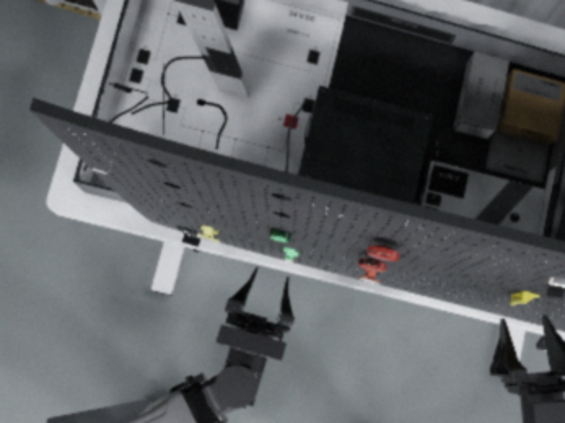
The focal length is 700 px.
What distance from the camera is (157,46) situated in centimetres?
134.5

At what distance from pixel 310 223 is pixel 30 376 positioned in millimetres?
1483

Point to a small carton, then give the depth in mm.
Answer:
[523, 111], 1281 mm

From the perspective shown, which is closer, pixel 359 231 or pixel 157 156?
pixel 157 156

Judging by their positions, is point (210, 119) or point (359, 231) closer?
point (359, 231)

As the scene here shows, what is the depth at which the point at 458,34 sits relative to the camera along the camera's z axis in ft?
4.323

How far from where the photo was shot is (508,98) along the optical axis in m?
1.286

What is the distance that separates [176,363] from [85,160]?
130.3cm

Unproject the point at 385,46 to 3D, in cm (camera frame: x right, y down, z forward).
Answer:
(19.8, -30.9, 135.3)

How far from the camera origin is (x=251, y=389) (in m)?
0.917

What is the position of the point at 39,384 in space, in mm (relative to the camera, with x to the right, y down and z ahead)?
(-679, 494, 2028)

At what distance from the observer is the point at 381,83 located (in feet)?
4.384

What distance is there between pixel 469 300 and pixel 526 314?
10.5 centimetres

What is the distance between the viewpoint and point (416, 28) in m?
1.340

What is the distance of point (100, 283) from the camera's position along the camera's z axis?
2095 millimetres

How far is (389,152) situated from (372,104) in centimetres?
8.9

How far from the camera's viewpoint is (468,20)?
1375 millimetres

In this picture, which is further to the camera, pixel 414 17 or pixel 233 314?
pixel 414 17
